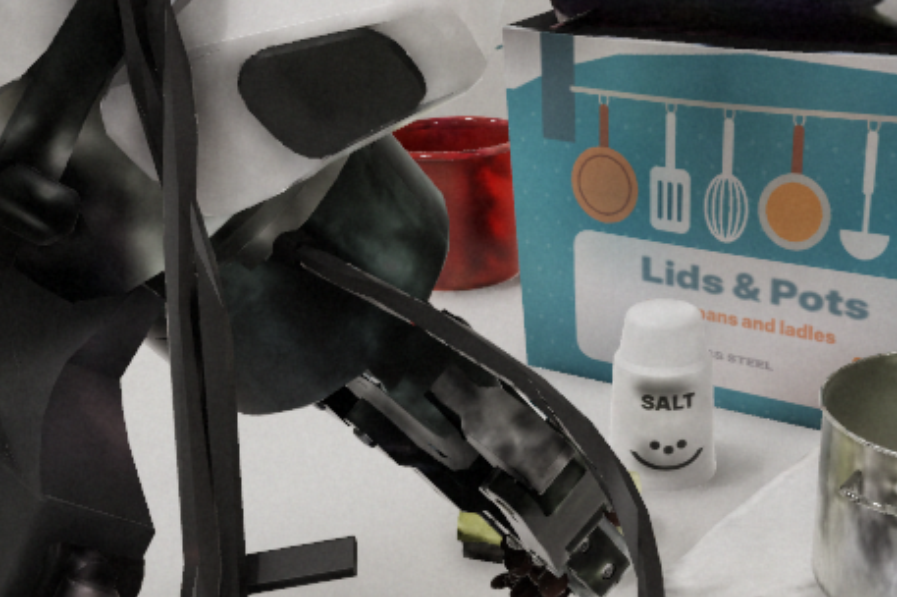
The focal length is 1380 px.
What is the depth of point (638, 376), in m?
0.54
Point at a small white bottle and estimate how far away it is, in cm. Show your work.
Pixel: (676, 352)
Edge pixels: (657, 298), (663, 492)
Apparent size = sqrt((663 - 657)^2 + (492 - 298)^2) = 194 px
Physical size: about 7.8 cm
Distance = focal length * physical size / apparent size = 1380 * 7.8 / 194 = 55.5 cm
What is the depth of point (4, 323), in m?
0.30
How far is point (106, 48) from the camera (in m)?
0.24
